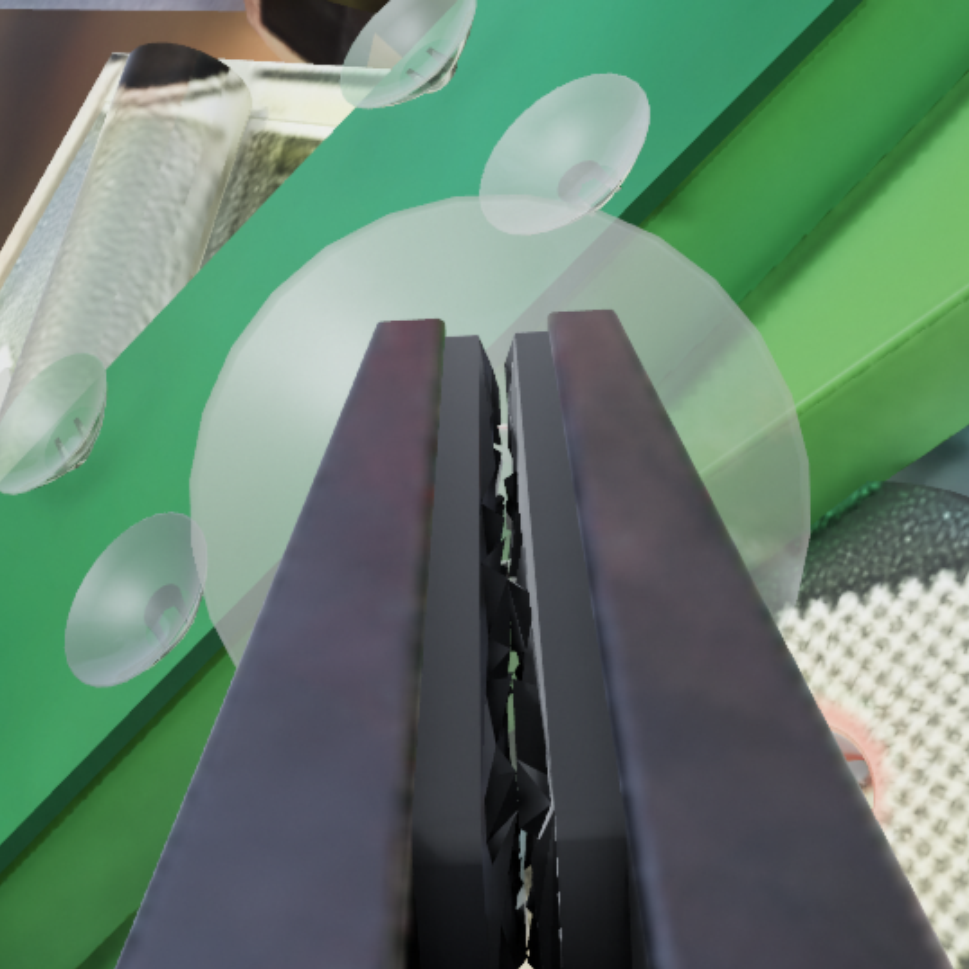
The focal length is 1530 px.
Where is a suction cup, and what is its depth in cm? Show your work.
Position in the image: (56, 433)
Edge pixels: (17, 493), (87, 353)
Apparent span = sqrt((87 - 17)^2 + (493 - 353)^2) = 157 px
Real span: about 4.2 cm
Distance from the camera = focal length * real span / apparent span = 1530 * 4.2 / 157 = 40.9 cm
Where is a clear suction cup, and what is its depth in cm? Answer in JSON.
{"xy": [141, 622], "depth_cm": 34.8}
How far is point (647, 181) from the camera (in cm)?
33.1
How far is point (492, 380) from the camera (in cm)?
8.8
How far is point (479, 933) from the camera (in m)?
0.044
